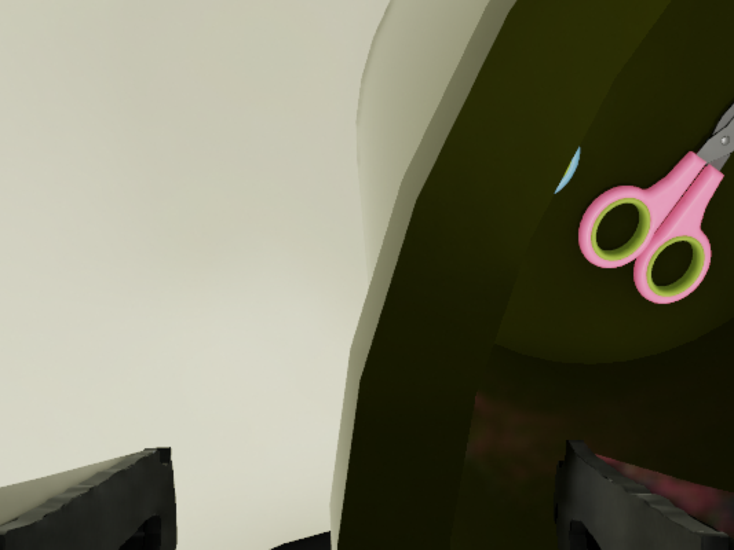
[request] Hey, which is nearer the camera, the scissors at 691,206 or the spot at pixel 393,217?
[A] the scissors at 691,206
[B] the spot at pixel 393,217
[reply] [B] the spot at pixel 393,217
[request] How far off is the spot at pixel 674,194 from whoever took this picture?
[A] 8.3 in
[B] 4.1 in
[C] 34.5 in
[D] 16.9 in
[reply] [D] 16.9 in
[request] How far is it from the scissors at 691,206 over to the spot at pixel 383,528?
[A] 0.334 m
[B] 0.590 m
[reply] [A] 0.334 m
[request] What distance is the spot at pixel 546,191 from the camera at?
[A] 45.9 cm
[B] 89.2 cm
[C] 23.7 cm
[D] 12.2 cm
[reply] [D] 12.2 cm
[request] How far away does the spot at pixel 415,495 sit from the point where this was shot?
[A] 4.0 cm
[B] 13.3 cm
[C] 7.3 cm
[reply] [B] 13.3 cm
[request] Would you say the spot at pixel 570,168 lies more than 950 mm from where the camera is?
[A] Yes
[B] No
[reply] [B] No
